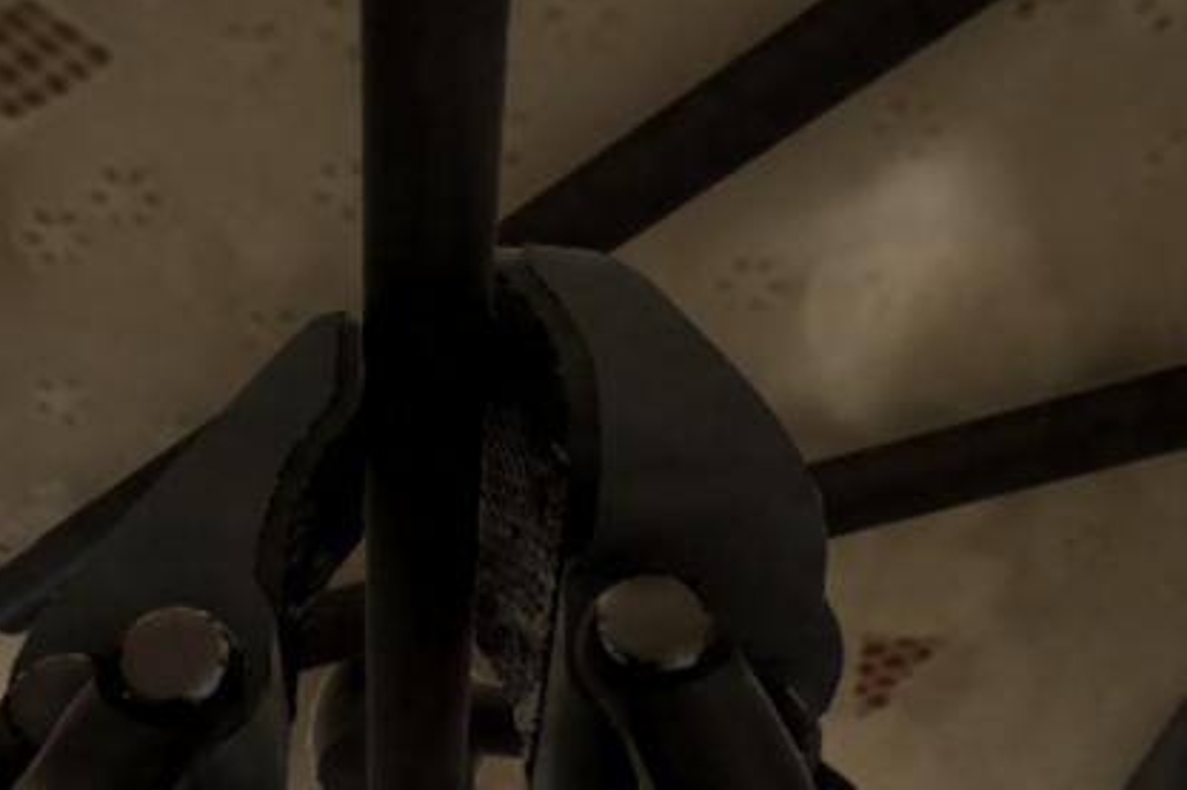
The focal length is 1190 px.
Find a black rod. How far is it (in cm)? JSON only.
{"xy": [689, 146], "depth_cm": 16.7}
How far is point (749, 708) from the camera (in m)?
0.07
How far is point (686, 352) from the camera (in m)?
0.09
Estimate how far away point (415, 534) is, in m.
0.13
